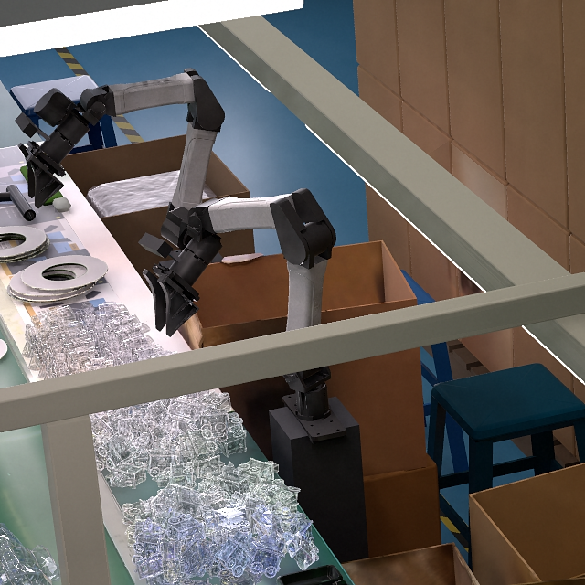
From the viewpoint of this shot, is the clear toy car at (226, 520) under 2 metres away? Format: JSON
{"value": false}
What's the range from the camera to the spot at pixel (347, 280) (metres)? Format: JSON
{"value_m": 4.98}
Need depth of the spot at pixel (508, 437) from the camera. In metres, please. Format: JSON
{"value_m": 4.92}
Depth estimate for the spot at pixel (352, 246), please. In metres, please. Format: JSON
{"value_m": 4.95}
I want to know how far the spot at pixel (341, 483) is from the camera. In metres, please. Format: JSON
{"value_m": 4.38}
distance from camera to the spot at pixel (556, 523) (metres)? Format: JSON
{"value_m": 4.79}
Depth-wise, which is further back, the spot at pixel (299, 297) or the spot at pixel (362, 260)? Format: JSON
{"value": "spot at pixel (362, 260)"}
